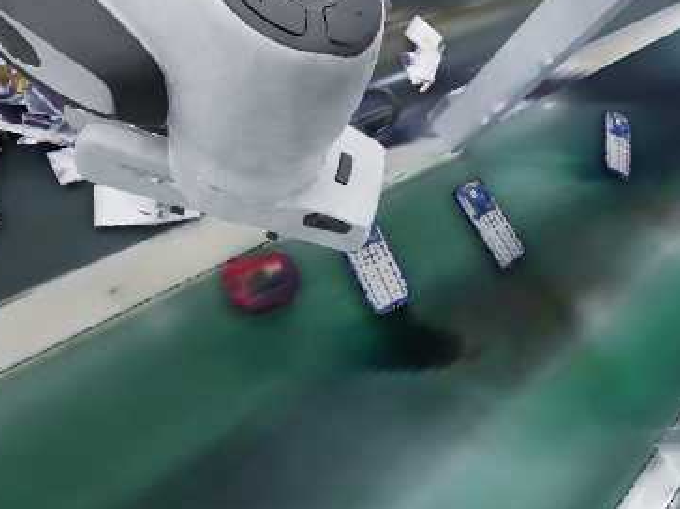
Estimate the camera's range to the green conveyor belt near (607, 324). (in m) Reply in plain English. In this image, the depth of the green conveyor belt near (607, 324) is roughly 0.627 meters.
Between the point at (549, 122) and the point at (652, 238), how far is it, in m? Reply in plain English. The actual distance between the point at (652, 238) and the point at (549, 122) is close to 0.225 meters.
How far away does the point at (105, 350) sit from the point where this was shot, in m? Reply in plain English. Relative to the camera, the point at (105, 350) sits at a depth of 0.471 meters.
Less than 0.23 meters between the lens and the phone circuit board near (364, 264)? True or false? false
What's the z-distance of the point at (145, 440) from the camera, in m? Reply in plain English. Along the camera's viewing axis, the point at (145, 440) is 0.461 meters out.
The point at (652, 238): less than 0.3 meters from camera? True or false? false
depth check: the point at (549, 122) beyond the point at (55, 231)? True or false? true
